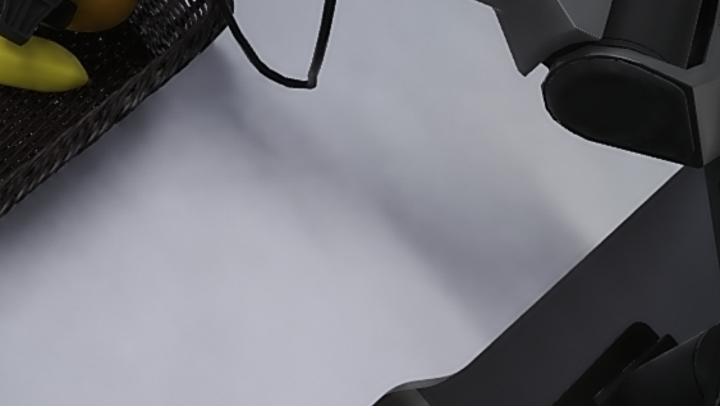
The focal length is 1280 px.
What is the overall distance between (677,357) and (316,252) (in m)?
0.248

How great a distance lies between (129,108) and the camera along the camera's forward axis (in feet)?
2.487

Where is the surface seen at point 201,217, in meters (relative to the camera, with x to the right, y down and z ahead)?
(-0.107, 0.009, 0.856)

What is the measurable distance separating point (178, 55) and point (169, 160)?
0.103m

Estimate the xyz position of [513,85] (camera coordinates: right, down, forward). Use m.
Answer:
(0.118, -0.091, 1.008)

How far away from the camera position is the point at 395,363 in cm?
86.9

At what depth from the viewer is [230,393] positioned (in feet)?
2.666

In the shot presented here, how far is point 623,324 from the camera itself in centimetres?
134.1

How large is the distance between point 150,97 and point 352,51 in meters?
0.166

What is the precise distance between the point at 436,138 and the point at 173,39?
0.219 m

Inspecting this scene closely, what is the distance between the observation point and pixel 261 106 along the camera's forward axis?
0.910 metres

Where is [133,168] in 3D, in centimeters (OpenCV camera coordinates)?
(-15.1, -2.3, 85.0)

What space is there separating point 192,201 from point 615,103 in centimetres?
34.7

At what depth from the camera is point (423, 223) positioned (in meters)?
0.924

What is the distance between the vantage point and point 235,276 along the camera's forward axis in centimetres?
84.8

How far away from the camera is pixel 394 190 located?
3.036ft

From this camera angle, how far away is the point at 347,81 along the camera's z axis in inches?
37.32
